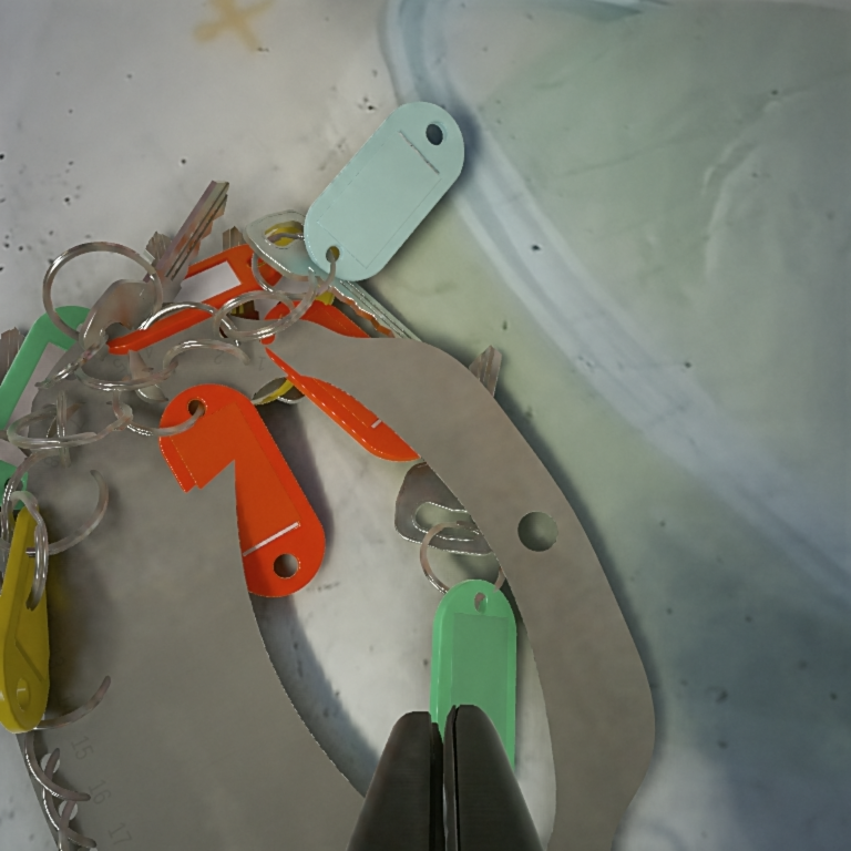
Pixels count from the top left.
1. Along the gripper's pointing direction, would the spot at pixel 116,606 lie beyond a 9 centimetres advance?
no
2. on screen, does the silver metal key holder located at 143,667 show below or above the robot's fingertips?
The silver metal key holder located at 143,667 appears above the robot's fingertips in the picture.
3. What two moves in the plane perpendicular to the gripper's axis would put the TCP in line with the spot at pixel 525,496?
It's 1.8 centimetres right and 2.1 centimetres down in the gripper's frame.
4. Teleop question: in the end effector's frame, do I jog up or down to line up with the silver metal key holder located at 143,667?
Move down.
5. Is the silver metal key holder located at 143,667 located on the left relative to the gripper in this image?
yes
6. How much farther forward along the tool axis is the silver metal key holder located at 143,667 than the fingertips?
5.2 centimetres or so.
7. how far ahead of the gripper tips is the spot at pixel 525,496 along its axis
Around 8.2 centimetres to go.
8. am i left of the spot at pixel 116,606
no
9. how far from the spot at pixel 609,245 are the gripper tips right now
14.2 centimetres from the fingertips.
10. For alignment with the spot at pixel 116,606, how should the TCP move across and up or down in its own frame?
To line the gripper up with the spot at pixel 116,606 in its own frame, it should move 6.6 centimetres left and 3.4 centimetres down.
